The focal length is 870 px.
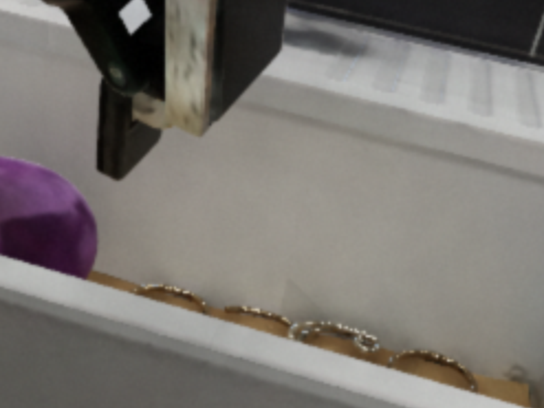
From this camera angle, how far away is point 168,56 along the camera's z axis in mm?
174

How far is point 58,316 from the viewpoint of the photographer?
18.5cm

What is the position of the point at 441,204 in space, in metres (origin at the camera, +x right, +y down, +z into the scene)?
(0.063, 0.000, 0.328)

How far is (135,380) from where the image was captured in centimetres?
18.7

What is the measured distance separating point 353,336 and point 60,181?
0.434 ft

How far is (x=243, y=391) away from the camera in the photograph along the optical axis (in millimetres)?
182

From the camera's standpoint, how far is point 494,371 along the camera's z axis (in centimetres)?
35.0

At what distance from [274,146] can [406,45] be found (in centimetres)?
10.8

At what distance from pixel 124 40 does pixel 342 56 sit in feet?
0.640

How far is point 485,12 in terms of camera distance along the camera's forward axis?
1.352 ft

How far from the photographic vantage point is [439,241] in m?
0.334

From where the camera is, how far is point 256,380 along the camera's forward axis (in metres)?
0.180

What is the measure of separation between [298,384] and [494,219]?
0.169 metres

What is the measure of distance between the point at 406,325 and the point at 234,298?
7.2cm

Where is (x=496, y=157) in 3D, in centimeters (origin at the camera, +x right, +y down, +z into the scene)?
(8.0, -1.6, 31.6)

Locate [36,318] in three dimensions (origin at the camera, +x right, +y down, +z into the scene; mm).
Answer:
(-51, 25, 187)

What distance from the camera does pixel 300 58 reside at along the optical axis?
1.154 feet
